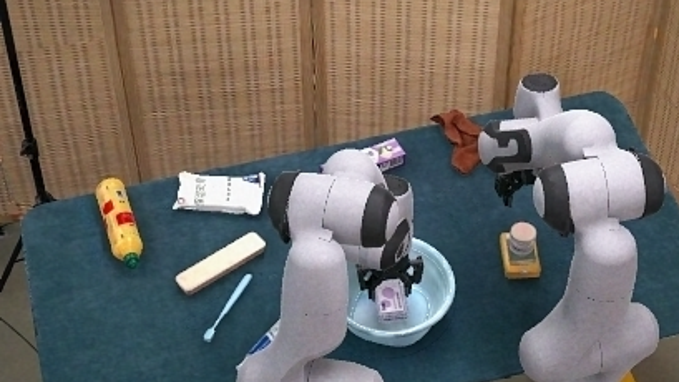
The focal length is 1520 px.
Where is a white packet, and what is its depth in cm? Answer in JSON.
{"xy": [241, 200], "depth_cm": 332.9}
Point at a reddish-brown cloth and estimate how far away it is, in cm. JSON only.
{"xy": [468, 158], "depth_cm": 344.7}
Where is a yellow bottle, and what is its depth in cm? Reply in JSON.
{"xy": [105, 191], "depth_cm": 328.8}
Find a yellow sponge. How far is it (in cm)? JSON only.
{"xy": [508, 268], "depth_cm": 322.4}
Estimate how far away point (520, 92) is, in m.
2.885
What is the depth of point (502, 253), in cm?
326.8
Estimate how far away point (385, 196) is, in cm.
247.1
